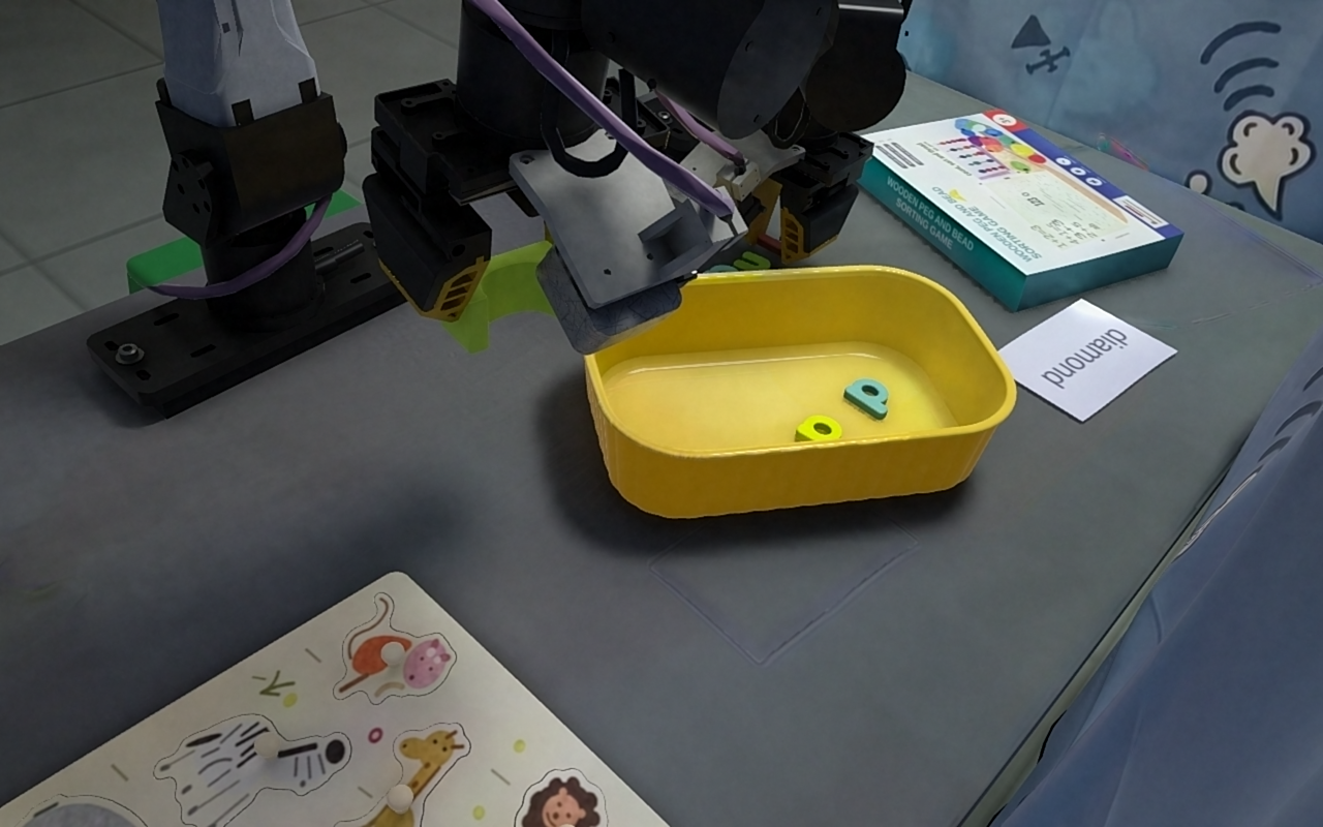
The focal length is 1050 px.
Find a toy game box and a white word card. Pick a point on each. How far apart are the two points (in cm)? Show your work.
Toy game box: pixel (951, 189), depth ≈ 81.8 cm
White word card: pixel (1085, 356), depth ≈ 72.4 cm
Difference in the image plane ≈ 15.0 cm
Depth difference = 81.8 - 72.4 = 9.4 cm
Total distance = sqrt(difference in the image plane^2 + depth difference^2) = sqrt(15.0^2 + 9.4^2) = 17.7 cm
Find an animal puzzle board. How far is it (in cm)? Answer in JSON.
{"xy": [120, 769], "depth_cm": 43.9}
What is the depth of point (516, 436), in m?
0.617
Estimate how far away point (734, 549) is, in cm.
56.8
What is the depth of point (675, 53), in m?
0.320
